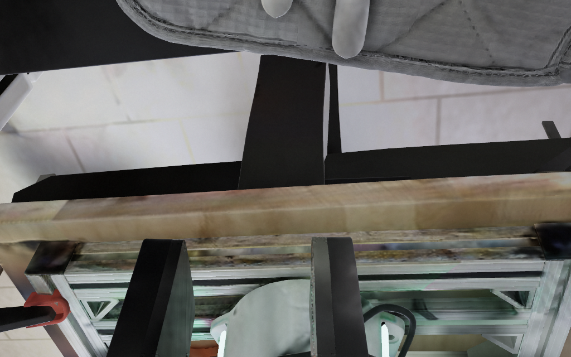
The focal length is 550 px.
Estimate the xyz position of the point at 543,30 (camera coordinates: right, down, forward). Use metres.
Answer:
(0.107, -0.061, 0.230)

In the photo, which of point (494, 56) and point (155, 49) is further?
point (155, 49)

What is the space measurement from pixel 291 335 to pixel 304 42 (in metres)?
0.292

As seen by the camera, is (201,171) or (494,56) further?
(201,171)

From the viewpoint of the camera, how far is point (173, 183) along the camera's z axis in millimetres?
571

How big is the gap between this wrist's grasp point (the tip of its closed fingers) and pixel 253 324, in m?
0.401

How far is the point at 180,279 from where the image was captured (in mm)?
95

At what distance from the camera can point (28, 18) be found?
1.239 ft

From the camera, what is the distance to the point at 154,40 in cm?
38.2

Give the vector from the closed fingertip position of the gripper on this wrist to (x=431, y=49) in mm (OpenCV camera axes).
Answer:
(70, -74, 134)

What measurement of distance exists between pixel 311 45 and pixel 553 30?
101 mm

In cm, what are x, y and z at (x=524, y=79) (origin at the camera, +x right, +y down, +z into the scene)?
(10.5, -4.4, 24.5)

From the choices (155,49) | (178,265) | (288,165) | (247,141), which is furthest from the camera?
(247,141)

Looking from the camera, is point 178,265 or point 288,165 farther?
point 288,165

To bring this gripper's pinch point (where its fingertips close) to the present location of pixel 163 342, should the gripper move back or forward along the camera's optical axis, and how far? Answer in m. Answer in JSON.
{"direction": "back", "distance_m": 0.022}

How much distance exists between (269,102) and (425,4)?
437mm

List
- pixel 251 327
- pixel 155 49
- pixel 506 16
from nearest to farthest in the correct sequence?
1. pixel 506 16
2. pixel 155 49
3. pixel 251 327

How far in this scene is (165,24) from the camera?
24.2 centimetres

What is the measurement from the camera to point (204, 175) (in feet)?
1.886

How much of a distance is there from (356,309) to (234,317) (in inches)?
17.81

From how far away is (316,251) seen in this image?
9.4 cm

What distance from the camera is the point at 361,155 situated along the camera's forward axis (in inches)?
22.67

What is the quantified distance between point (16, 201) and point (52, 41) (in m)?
0.252

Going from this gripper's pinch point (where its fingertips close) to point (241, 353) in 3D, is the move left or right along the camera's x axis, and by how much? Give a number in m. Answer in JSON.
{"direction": "left", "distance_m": 0.032}

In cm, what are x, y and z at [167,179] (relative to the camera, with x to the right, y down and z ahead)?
(-12.3, 0.1, 57.6)

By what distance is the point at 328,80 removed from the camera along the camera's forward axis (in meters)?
0.742

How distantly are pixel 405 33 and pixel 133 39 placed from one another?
0.217 meters
